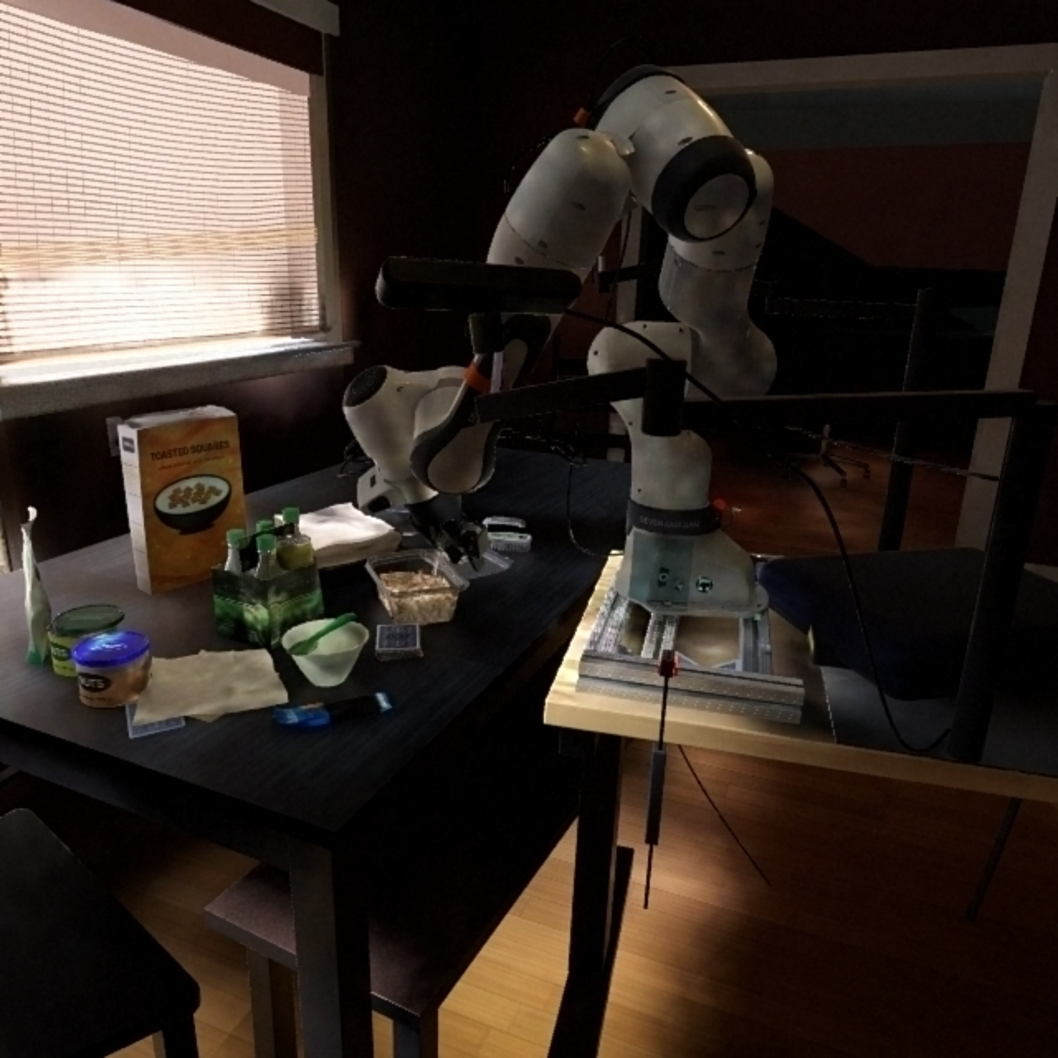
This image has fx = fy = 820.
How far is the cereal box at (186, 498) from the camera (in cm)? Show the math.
Physical size ≈ 30.4 cm
Edges: (175, 410), (197, 581)
Size in pixels = √((197 − 175)² + (581 − 410)²) = 172 px
Depth = focal length × physical size ÷ size in pixels = 820 × 30.4 ÷ 172 = 144.9 cm
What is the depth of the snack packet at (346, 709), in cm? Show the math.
Physical size ≈ 14.2 cm
Edges: (276, 719), (389, 703)
Size in pixels = √((389 − 276)² + (719 − 703)²) = 114 px
Depth = focal length × physical size ÷ size in pixels = 820 × 14.2 ÷ 114 = 102.1 cm
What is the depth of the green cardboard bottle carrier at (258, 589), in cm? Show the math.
Physical size ≈ 15.6 cm
Edges: (213, 596), (318, 581)
Size in pixels = √((318 − 213)² + (596 − 581)²) = 106 px
Depth = focal length × physical size ÷ size in pixels = 820 × 15.6 ÷ 106 = 120.7 cm
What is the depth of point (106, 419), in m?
2.23
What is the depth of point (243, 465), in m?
2.76
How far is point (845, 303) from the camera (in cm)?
136.4
